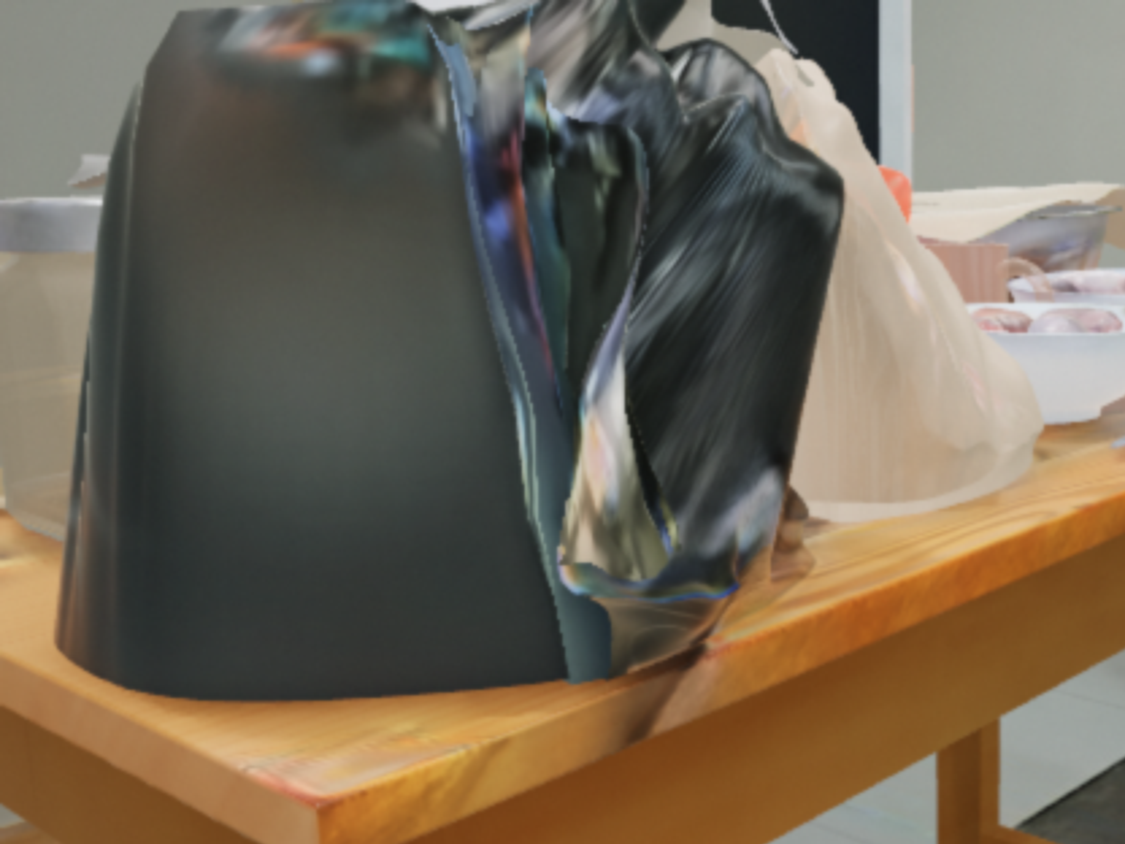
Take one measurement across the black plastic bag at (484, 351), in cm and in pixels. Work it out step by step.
Physical span ≈ 24.1 cm
Edges: (84, 351), (814, 351)
Apparent span = 814 - 84 = 730 px
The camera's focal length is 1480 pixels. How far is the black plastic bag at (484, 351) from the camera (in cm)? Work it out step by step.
Distance from the camera = focal length × physical span / apparent span = 1480 × 24.1 / 730 = 48.9 cm
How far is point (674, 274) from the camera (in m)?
0.490
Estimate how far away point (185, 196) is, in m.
0.439
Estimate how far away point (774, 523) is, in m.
0.519
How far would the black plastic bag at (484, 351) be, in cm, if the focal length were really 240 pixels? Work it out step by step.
Distance from the camera = focal length × physical span / apparent span = 240 × 24.1 / 730 = 7.9 cm
